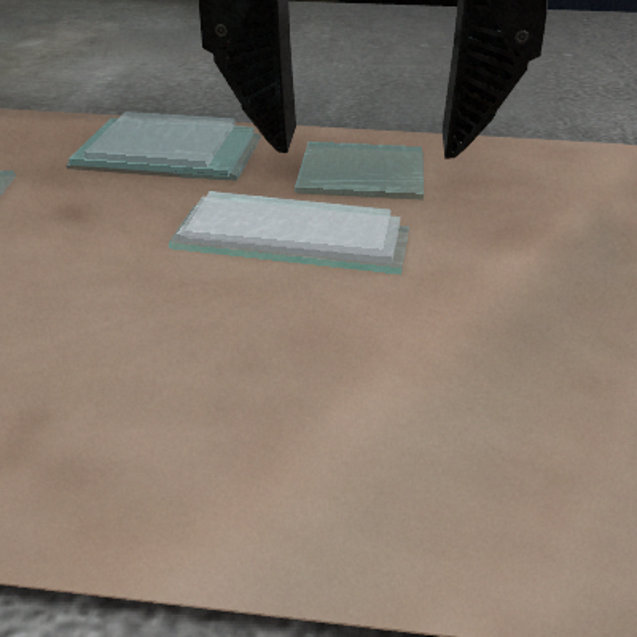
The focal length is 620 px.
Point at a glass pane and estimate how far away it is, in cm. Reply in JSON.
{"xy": [368, 163], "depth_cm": 27.4}
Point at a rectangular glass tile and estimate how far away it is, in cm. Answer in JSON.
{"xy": [211, 249], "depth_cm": 22.4}
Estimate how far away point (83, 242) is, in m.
0.230
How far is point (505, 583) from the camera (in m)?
0.133
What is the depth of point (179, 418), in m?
0.167
